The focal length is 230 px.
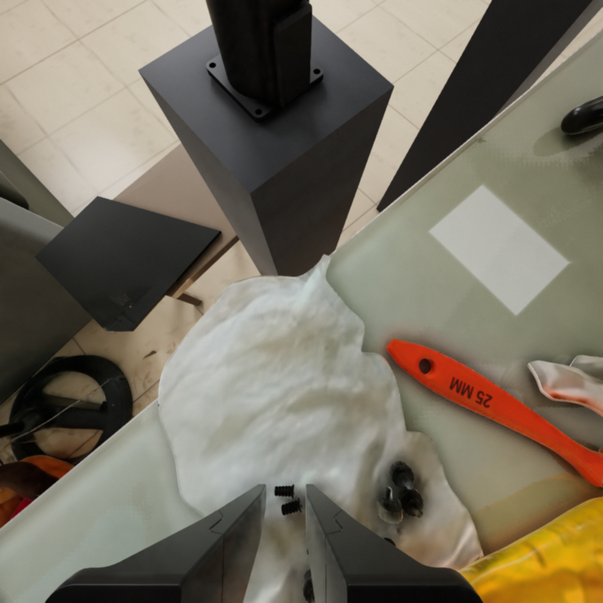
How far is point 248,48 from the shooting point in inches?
5.29

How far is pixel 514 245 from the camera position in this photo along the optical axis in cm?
14.7

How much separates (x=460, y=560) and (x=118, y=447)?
18.8 centimetres

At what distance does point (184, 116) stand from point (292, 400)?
21.2 centimetres

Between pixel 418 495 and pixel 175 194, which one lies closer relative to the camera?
pixel 418 495

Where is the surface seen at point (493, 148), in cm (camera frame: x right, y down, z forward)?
(13.5, -10.8, 16.0)

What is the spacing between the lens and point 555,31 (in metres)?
0.380

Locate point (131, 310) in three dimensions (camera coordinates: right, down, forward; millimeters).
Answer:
(-381, 19, 505)

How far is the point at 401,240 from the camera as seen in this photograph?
0.483ft

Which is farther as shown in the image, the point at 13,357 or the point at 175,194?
the point at 13,357

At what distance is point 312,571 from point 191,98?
279 millimetres

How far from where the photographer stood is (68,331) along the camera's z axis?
0.882m

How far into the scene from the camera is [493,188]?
154mm

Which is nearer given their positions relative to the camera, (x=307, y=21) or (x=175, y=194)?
(x=307, y=21)

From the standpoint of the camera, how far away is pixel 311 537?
8.5 centimetres

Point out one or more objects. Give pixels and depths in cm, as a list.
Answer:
- black handled screwdriver [583, 121]: 14.7 cm
- black panel [129, 261]: 52.6 cm
- small crumpled white wipe [582, 390]: 11.3 cm
- low stool [179, 178]: 57.6 cm
- orange handled brush [467, 387]: 12.5 cm

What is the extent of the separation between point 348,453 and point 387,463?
2.1 centimetres

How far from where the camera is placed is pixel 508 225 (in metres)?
0.149
